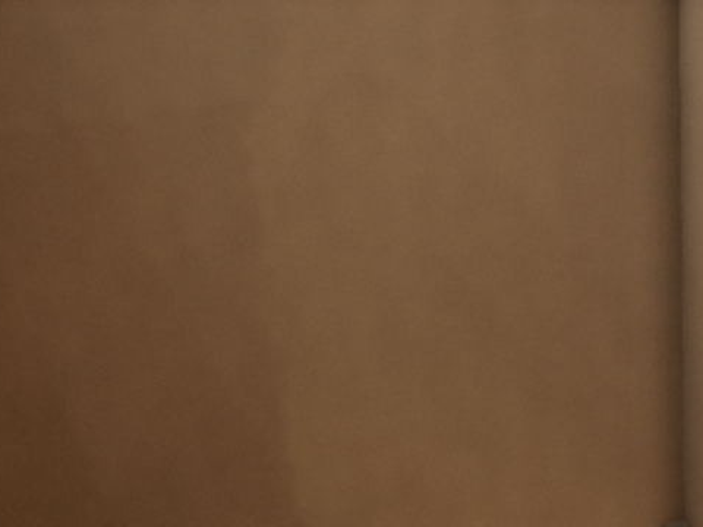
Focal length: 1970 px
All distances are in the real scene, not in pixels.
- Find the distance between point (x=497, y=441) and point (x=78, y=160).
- around 79 millimeters
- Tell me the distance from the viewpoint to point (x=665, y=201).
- around 282 millimeters
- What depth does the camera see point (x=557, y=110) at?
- around 272 millimeters
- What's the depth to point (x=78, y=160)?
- around 262 millimeters
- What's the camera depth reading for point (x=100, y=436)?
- around 285 millimeters
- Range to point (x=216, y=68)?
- around 259 millimeters
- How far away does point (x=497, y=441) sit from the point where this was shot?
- around 298 millimeters
